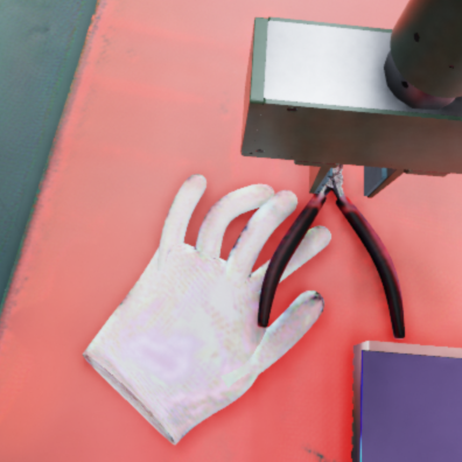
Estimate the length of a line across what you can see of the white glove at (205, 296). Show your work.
True size ≈ 17.6 cm
Edges: (115, 389), (297, 203)
Size in the image = √((297 - 115)² + (389 - 203)²) = 260 px
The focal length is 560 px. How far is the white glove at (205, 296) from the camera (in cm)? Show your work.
Distance from the camera = focal length × true size / size in the image = 560 × 17.6 / 260 = 37.9 cm
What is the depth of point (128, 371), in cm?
36.4
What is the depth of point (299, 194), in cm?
42.9
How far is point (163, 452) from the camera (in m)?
0.357
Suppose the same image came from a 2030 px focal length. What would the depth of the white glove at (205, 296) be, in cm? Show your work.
Distance from the camera = focal length × true size / size in the image = 2030 × 17.6 / 260 = 137.4 cm
